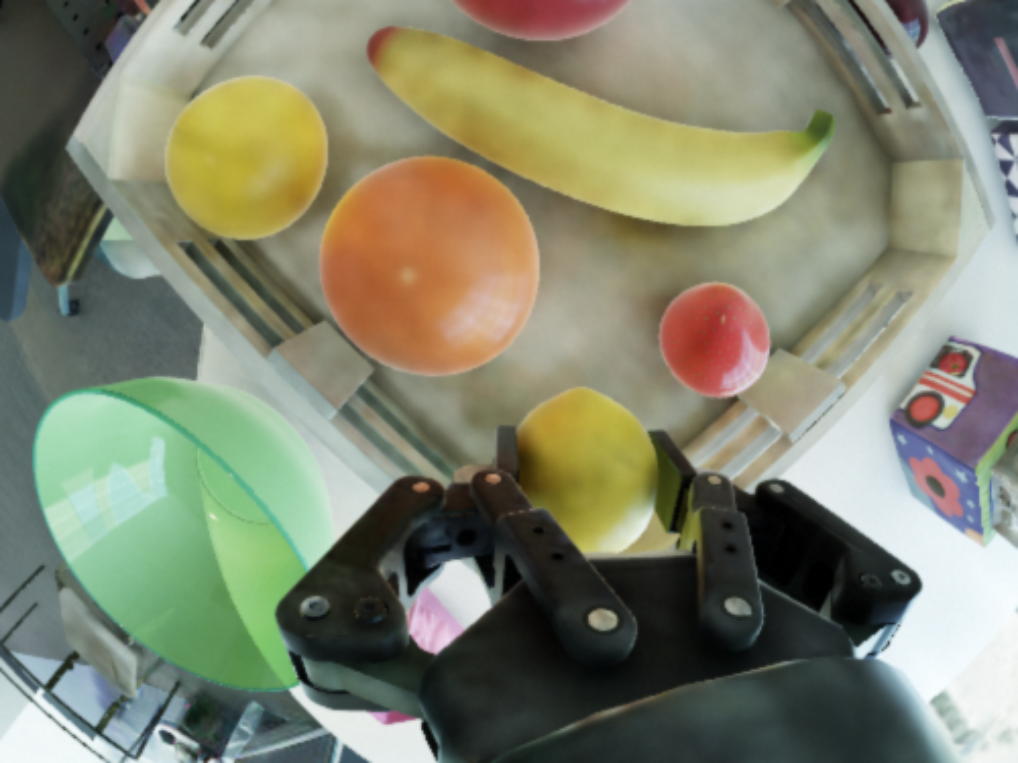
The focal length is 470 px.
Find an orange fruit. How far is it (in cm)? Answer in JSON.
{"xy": [400, 271], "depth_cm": 11.4}
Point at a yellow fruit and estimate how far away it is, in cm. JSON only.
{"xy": [233, 141], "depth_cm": 11.8}
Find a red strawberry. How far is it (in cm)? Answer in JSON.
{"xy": [723, 334], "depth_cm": 14.5}
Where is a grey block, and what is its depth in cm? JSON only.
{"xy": [1006, 499], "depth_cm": 12.3}
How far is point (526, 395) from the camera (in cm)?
19.9
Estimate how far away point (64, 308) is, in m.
1.168
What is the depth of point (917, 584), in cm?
6.7
